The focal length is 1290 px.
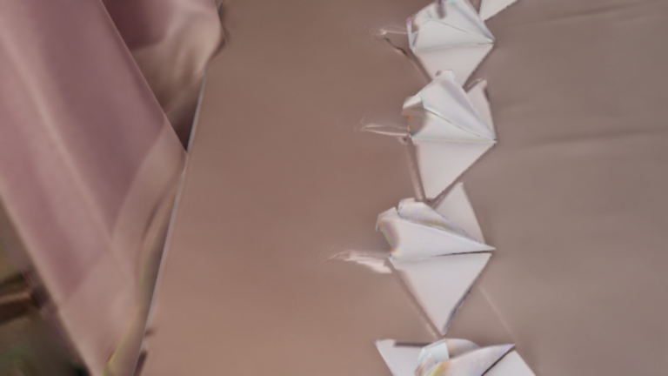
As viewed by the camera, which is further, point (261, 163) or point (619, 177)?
point (261, 163)

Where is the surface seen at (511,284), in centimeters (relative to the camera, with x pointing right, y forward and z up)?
(10.7, 78.2, -5.8)

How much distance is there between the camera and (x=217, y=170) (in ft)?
3.18

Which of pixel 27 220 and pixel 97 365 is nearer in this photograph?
pixel 27 220

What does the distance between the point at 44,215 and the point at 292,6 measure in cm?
38.9

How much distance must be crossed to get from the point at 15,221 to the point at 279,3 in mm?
416

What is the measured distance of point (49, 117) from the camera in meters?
0.82

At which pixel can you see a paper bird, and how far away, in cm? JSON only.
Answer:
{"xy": [449, 124], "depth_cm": 89.5}

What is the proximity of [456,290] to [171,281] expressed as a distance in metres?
0.21

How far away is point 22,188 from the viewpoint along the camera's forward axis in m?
0.79

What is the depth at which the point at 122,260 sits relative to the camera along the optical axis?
885mm

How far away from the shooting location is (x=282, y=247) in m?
0.88

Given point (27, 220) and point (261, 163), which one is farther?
point (261, 163)

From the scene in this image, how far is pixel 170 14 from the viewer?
1.05 meters

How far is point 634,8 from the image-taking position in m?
0.97

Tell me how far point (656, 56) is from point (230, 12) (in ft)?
1.32

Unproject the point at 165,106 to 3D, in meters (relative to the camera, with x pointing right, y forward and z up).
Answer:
(-0.143, 1.098, 0.069)

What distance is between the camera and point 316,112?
3.242 ft
